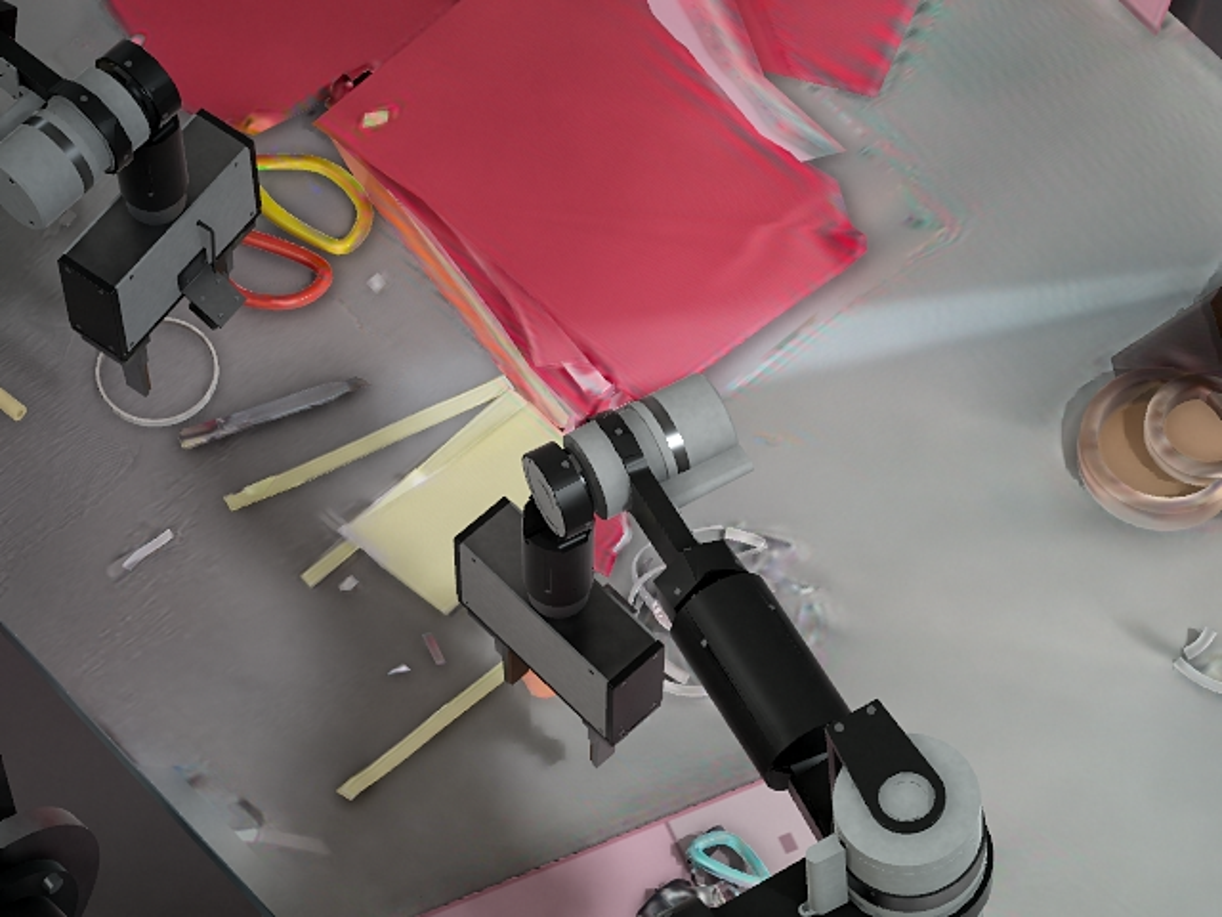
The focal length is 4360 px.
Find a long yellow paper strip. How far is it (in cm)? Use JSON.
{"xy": [443, 715], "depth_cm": 285.3}
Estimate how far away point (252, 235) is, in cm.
302.1
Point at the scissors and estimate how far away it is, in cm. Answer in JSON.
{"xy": [312, 234], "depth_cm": 302.2}
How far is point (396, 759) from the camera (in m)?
2.839
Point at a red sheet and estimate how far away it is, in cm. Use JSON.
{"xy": [673, 180], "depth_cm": 304.3}
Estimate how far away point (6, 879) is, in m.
2.352
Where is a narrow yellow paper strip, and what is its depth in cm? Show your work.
Location: (302, 476)
Endpoints: (229, 504), (509, 382)
Size in pixels = sqrt((509 - 229)^2 + (504 - 382)^2) = 305 px
Actual size: about 20.9 cm
Depth = focal length * actual size / size in pixels = 4360 * 20.9 / 305 = 298.8 cm
